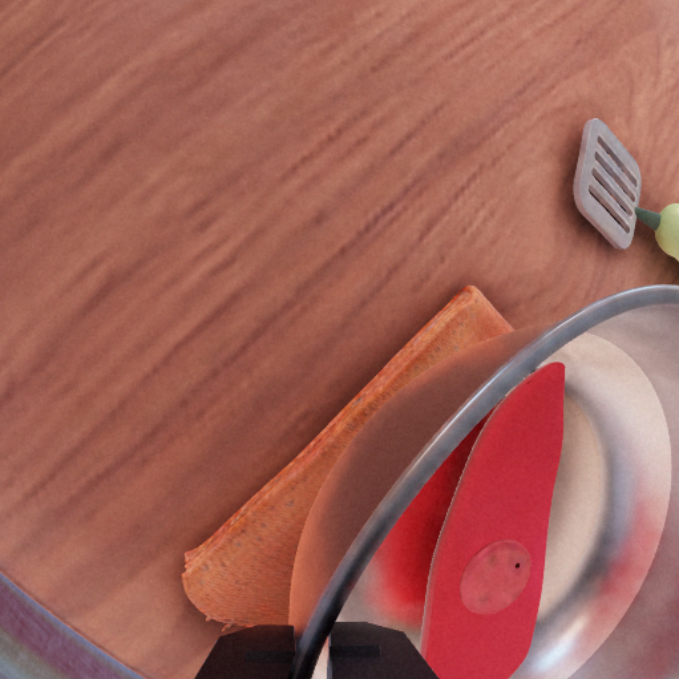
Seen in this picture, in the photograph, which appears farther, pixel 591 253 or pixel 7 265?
pixel 591 253

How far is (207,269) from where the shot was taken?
0.351ft

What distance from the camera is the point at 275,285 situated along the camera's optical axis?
4.41 inches

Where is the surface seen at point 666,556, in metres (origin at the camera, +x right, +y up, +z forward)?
(0.091, -0.060, 0.109)

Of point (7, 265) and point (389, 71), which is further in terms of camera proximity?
point (389, 71)

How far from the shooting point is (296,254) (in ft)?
0.371

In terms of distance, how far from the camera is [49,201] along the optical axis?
9.4 centimetres

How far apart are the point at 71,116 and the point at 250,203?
0.156 feet

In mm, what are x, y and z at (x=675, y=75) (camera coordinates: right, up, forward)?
(148, 108, 159)

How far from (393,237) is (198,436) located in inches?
2.62

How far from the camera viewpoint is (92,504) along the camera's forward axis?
0.102m

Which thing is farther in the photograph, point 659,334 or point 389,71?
point 389,71

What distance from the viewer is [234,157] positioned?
0.107m

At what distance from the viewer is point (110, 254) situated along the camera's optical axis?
0.100 metres

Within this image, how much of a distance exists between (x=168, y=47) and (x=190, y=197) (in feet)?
0.128

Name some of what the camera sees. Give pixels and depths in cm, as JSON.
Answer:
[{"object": "flat red pointed slab", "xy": [481, 617], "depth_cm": 9.7}]

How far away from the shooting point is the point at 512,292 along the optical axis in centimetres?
13.3

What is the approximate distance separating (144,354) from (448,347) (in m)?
0.070
